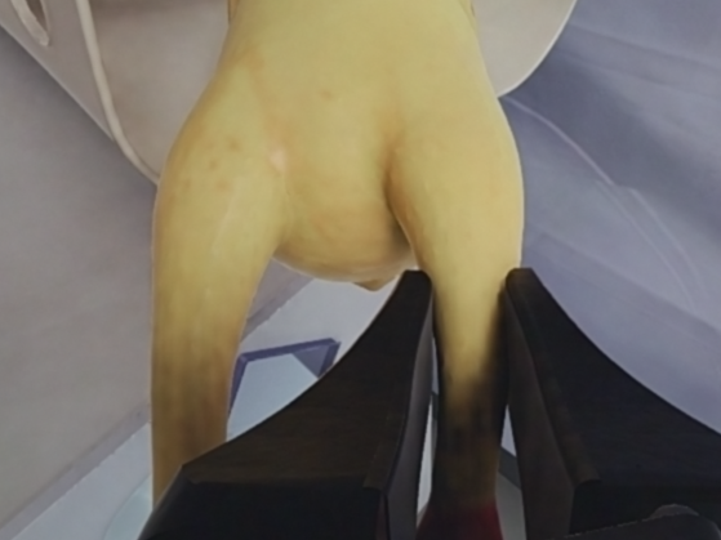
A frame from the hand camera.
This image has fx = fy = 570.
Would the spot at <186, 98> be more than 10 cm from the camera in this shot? yes
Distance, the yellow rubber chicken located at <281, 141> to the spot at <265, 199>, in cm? Close to 1.4 cm.
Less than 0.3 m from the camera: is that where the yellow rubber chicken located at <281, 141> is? yes
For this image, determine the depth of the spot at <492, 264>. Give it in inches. 4.5 in.
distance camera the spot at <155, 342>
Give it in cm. The depth is 12.6 cm.
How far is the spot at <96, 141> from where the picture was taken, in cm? Around 31.1 cm.
